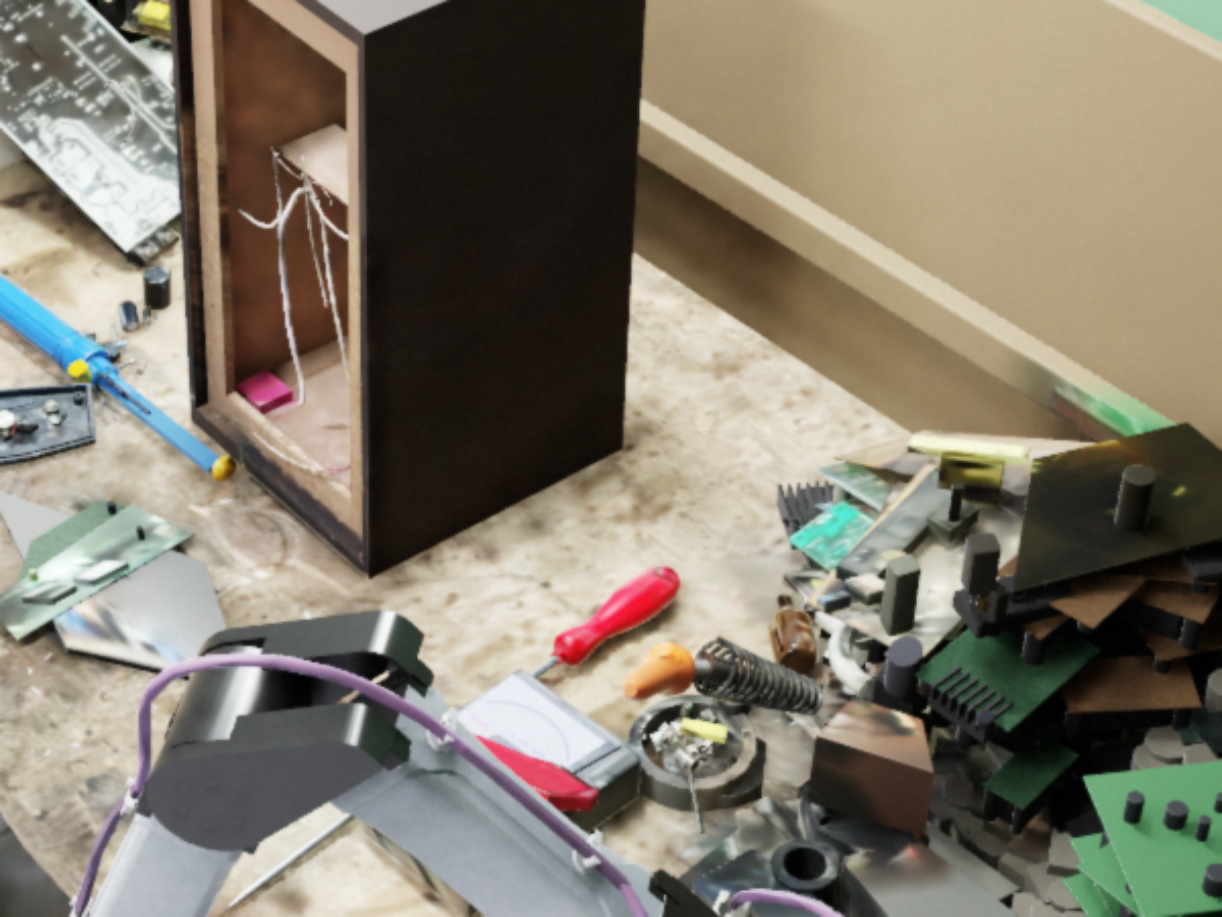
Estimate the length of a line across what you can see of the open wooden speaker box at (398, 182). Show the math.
Actual span ≈ 31.4 cm
Opposite edges: (179, 194), (637, 170)
Apparent span = √((637 − 179)² + (194 − 170)²) = 459 px
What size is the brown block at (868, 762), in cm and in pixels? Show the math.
Actual span ≈ 7.3 cm
Opposite edges: (814, 744), (932, 783)
Apparent span = √((932 − 814)² + (783 − 744)²) = 124 px
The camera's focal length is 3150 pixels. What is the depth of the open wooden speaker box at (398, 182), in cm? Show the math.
Distance from the camera = focal length × actual span ÷ apparent span = 3150 × 31.4 ÷ 459 = 215.5 cm
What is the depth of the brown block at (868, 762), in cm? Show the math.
Distance from the camera = focal length × actual span ÷ apparent span = 3150 × 7.3 ÷ 124 = 185.4 cm
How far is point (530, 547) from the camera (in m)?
2.171
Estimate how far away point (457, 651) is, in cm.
209.0
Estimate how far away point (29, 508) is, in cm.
219.0
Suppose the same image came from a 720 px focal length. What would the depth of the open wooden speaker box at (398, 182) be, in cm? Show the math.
Distance from the camera = focal length × actual span ÷ apparent span = 720 × 31.4 ÷ 459 = 49.3 cm
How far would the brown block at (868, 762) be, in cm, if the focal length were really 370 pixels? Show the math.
Distance from the camera = focal length × actual span ÷ apparent span = 370 × 7.3 ÷ 124 = 21.8 cm
